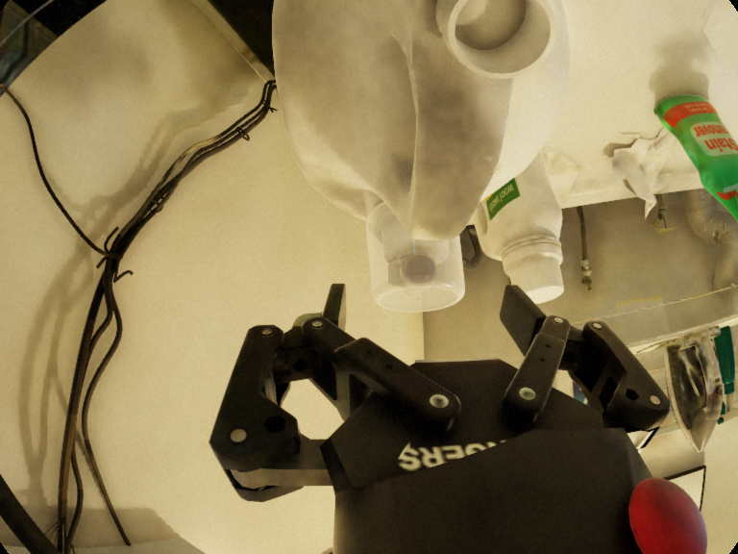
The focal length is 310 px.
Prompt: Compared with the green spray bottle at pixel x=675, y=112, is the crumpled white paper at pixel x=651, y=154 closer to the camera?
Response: No

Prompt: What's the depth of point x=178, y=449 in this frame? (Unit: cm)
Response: Approx. 17.9 cm

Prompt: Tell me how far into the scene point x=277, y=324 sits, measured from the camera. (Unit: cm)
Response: Approx. 31.5 cm

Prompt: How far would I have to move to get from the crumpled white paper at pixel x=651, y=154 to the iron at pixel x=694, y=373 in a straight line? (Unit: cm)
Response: Approx. 42.4 cm

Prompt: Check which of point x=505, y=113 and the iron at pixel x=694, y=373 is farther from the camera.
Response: The iron at pixel x=694, y=373

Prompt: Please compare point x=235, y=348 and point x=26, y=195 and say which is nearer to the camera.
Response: Point x=26, y=195

